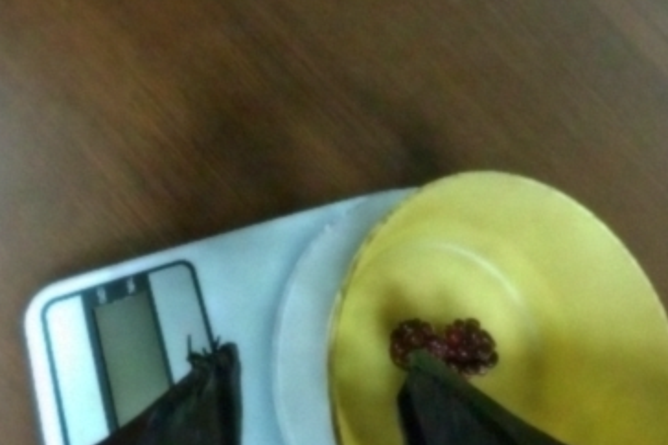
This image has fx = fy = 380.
Question for the scene: gripper goes 0.023m ahead in its facing direction — is the point at (567, 278) still beyond it? Reply YES or NO. YES
The gripper must shift which way to line up with the point at (567, 278), left or right? Right
What is the distance that the fingertips are from the point at (457, 13)? 0.263m
